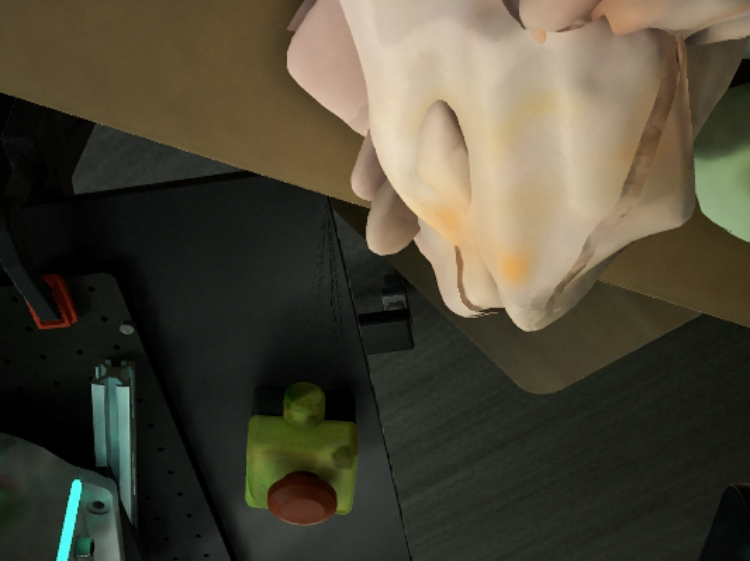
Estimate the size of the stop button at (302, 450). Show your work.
Physical size ≈ 9.2 cm
Edge pixels: (300, 524), (304, 382)
Size in the image = sqrt((304 - 300)^2 + (524 - 382)^2) = 142 px
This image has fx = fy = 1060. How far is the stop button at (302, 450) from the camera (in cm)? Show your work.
Distance from the camera = focal length * physical size / size in the image = 1060 * 9.2 / 142 = 68.7 cm
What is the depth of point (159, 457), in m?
0.766
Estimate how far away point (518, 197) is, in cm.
30.4
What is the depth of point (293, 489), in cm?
68.2
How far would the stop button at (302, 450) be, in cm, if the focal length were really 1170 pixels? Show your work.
Distance from the camera = focal length * physical size / size in the image = 1170 * 9.2 / 142 = 75.8 cm
